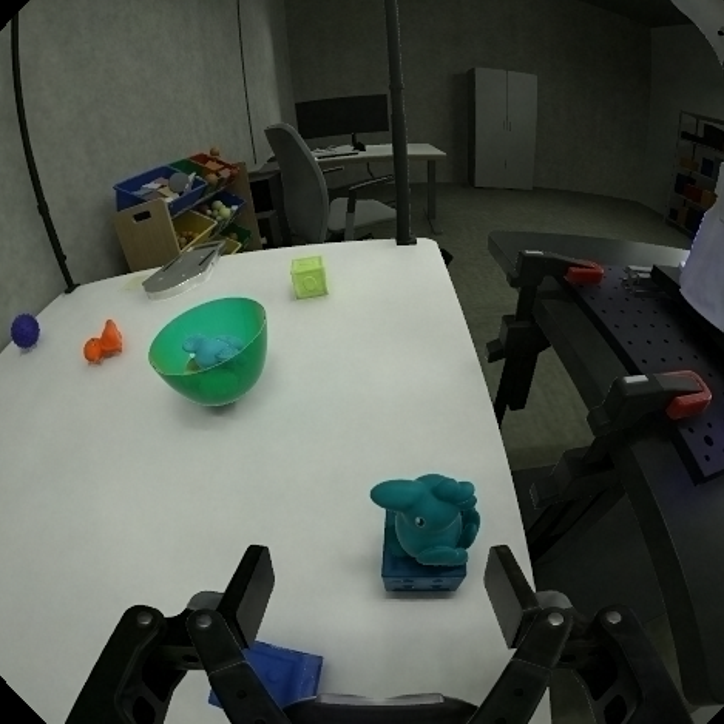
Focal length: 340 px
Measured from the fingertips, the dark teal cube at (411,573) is 0.083 m away.
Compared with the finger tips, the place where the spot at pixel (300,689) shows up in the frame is lower.
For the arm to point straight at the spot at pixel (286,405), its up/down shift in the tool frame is 0.014 m down.
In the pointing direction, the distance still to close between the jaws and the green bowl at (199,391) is 0.201 m.
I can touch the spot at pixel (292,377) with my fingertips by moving 0.105 m to the left, 0.010 m up and 0.292 m forward.
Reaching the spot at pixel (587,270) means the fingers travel 0.215 m to the right, 0.139 m up and 0.193 m forward.
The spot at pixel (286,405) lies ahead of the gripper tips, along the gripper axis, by 0.252 m.
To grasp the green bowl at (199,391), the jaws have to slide left.
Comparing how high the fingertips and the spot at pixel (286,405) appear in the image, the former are lower.
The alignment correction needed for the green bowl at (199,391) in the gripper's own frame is 0.185 m to the left and 0.013 m up.
